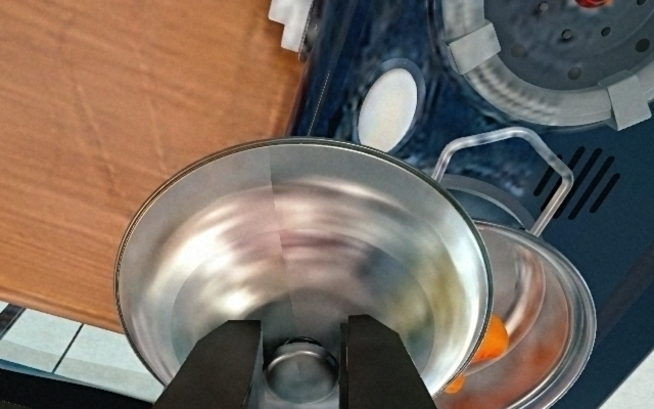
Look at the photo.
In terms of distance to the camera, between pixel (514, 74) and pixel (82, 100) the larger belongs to pixel (82, 100).
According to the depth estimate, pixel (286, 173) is 97 mm from the camera.
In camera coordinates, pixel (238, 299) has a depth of 104 mm.
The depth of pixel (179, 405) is 82 mm.
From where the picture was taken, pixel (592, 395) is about 217 mm away.
